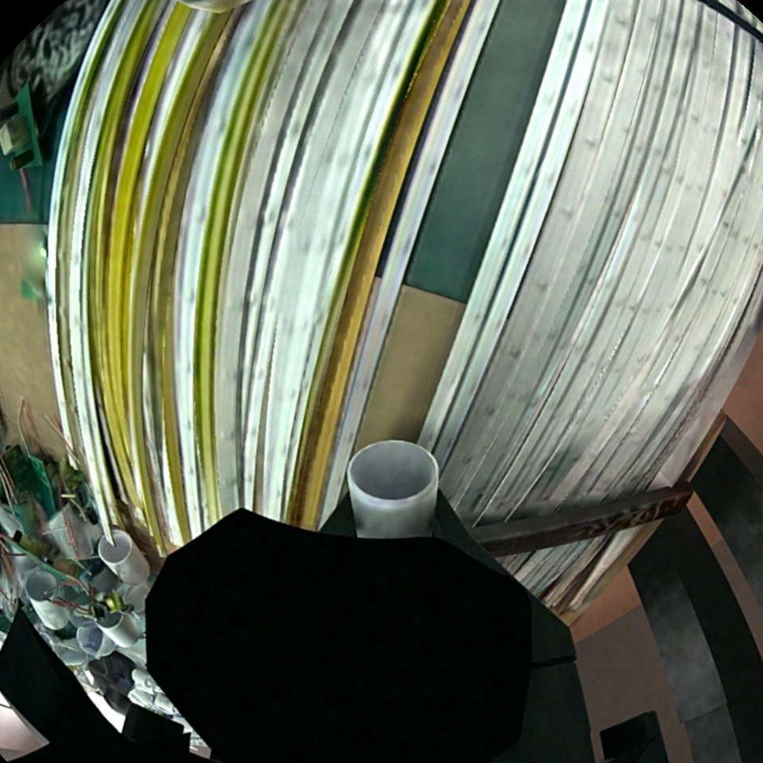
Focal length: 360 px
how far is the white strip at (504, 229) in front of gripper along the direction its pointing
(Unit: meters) 0.019 m more.
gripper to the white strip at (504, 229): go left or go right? The white strip at (504, 229)? right.
